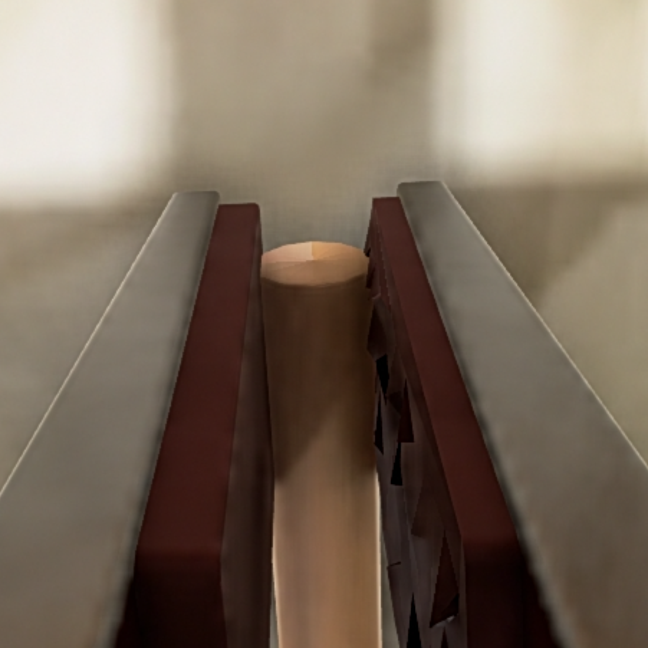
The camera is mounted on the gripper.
If you measured straight from point x=177, y=122 to point x=461, y=99 with a ruler, what would you get? Tell me briefly.
Answer:
Somewhere around 28 mm.
Let me know the depth of point x=513, y=167. Answer in a sentence.
Answer:
The camera is 96 mm from point x=513, y=167.
How far is point x=530, y=209 from point x=513, y=167? Tell me briefly.
Answer:
5 mm
Looking at this photo, what's the depth of point x=530, y=209? Answer in a sentence.
Answer:
It's about 97 mm away.
Is point x=177, y=122 more distant from the camera than 50 mm?
Answer:
yes
Along the viewing direction, how far away is point x=101, y=240? Tell me briefly.
Answer:
Roughly 97 mm.
Tell me the distance between point x=56, y=206 and point x=101, y=240. Tell me briefly.
Answer:
Just about 6 mm.
